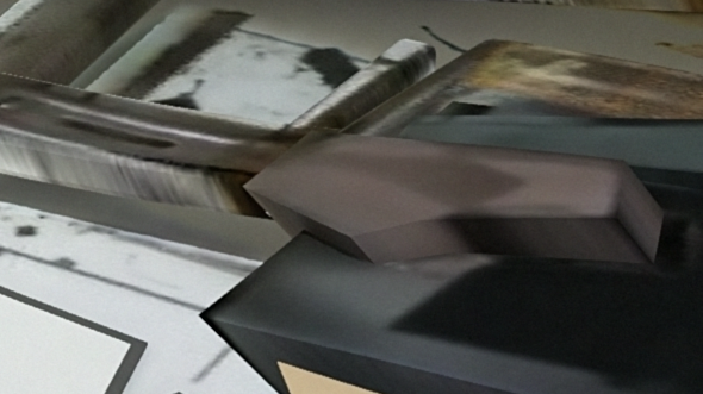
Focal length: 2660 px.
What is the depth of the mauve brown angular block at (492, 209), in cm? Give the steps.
Real size ≈ 15.2 cm
Opposite edges: (245, 188), (661, 224)
Apparent size = √((661 - 245)² + (224 - 188)²) = 418 px
Distance = focal length · real size / apparent size = 2660 · 15.2 / 418 = 96.7 cm
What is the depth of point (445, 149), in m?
0.987
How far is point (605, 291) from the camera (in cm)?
91.1
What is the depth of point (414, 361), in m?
0.882
